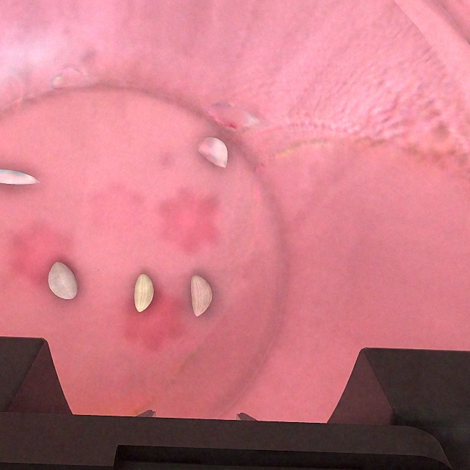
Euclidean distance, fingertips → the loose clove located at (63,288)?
Around 15.0cm.
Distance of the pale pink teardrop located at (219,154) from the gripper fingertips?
Around 17.1cm.
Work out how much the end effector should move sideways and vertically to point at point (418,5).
Right: 7.7cm and up: 11.9cm.
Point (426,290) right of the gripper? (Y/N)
Y.
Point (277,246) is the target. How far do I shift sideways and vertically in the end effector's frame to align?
Right: 4.7cm and down: 1.6cm.
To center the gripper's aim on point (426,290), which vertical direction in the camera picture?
Up.
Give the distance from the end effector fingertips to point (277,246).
Around 15.6cm.
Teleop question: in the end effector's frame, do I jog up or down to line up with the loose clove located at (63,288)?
Down.
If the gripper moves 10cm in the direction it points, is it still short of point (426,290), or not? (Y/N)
N.
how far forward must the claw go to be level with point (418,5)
Around 8.3cm.
